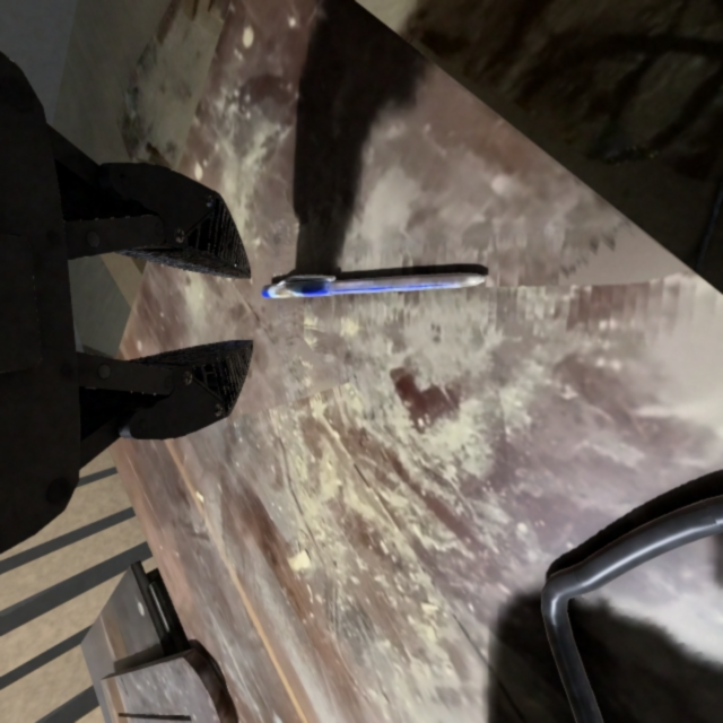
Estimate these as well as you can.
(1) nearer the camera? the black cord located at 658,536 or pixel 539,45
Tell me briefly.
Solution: Looks like the black cord located at 658,536.
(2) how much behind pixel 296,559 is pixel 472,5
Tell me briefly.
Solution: Roughly 701 millimetres farther from the camera.
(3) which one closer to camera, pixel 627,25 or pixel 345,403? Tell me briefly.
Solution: Should be pixel 345,403.
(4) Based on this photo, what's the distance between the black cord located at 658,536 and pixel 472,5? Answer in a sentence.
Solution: I get 1303 millimetres.
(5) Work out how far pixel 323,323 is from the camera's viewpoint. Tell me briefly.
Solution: 232 millimetres.
